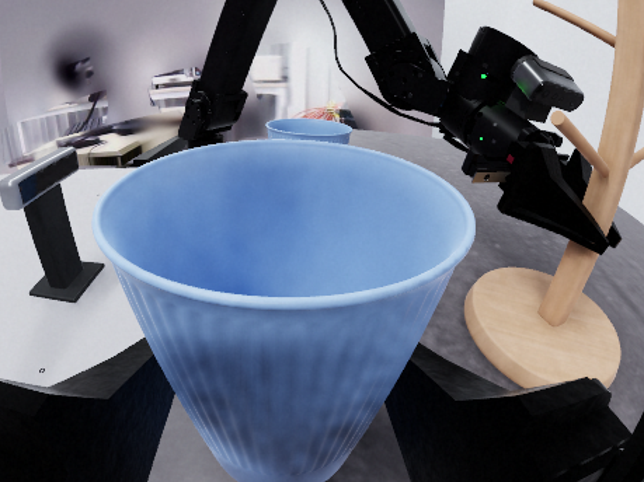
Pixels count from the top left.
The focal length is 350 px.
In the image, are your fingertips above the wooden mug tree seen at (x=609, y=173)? No.
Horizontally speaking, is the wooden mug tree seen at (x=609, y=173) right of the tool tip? yes
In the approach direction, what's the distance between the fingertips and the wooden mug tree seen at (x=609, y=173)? Roughly 49 millimetres ahead of the tips.
